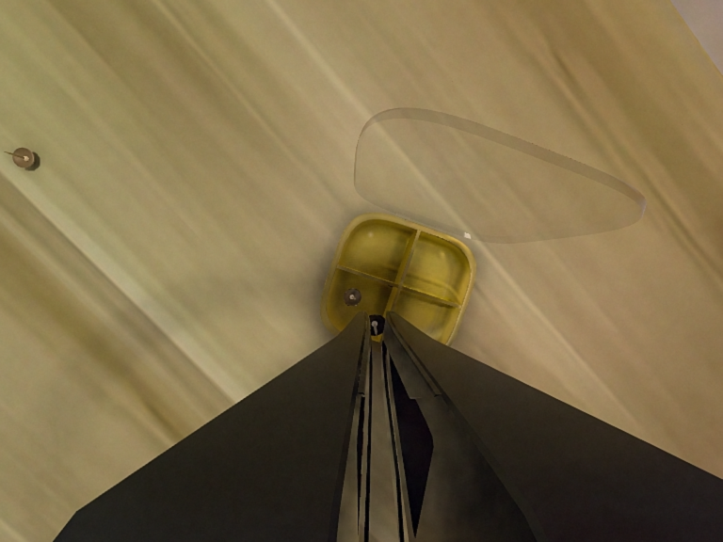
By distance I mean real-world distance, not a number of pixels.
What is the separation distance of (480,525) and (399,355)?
0.033 m

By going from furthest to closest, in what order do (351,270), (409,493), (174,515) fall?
(351,270), (409,493), (174,515)

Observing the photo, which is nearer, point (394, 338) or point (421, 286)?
point (394, 338)

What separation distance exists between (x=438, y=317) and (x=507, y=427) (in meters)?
0.109

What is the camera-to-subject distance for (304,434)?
0.025 m

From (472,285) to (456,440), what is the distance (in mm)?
102

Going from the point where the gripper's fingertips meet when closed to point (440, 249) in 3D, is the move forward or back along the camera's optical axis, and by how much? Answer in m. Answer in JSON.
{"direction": "forward", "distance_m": 0.035}

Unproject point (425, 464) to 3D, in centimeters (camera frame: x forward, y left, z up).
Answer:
(6.0, -1.7, -5.2)

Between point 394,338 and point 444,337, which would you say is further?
point 444,337

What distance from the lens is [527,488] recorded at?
1.9 centimetres

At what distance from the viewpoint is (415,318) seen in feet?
0.431

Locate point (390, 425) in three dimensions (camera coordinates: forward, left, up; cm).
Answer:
(6.7, -0.9, -4.6)

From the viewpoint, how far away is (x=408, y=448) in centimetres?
6.3

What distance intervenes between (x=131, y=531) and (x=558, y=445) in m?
0.038

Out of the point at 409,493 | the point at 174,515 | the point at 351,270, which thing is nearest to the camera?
the point at 174,515

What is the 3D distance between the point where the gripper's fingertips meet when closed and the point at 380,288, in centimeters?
3.8

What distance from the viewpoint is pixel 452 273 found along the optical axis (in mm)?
130

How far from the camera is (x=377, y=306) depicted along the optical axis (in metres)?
0.130

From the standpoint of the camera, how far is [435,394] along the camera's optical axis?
0.033m

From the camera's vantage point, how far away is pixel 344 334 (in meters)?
0.061

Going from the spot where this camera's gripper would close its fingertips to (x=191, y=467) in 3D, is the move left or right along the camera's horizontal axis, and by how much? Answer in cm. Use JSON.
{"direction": "left", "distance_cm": 2.1}

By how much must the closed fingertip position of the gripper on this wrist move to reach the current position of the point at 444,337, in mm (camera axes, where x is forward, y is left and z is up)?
(29, -40, -14)

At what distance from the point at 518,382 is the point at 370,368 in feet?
0.171

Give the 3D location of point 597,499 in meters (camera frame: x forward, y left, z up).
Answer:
(0.018, -0.019, -0.018)

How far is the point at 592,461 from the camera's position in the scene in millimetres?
22

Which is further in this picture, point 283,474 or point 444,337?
point 444,337

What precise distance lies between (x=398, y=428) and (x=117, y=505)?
0.210ft
